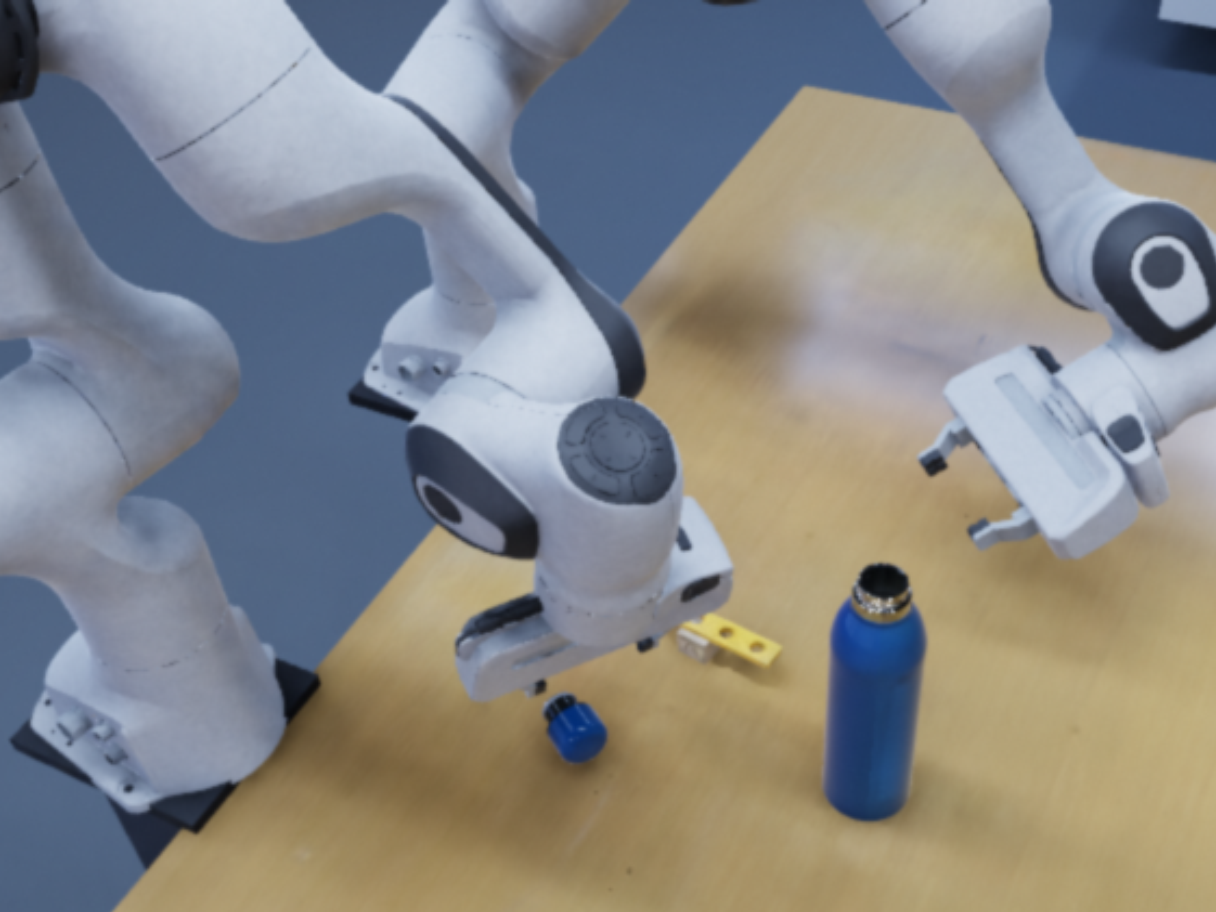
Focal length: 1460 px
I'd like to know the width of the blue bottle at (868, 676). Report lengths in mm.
I'd say 66 mm.
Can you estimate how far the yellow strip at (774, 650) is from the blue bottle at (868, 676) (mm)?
That's roughly 213 mm.
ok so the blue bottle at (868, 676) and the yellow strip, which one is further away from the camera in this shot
The yellow strip.
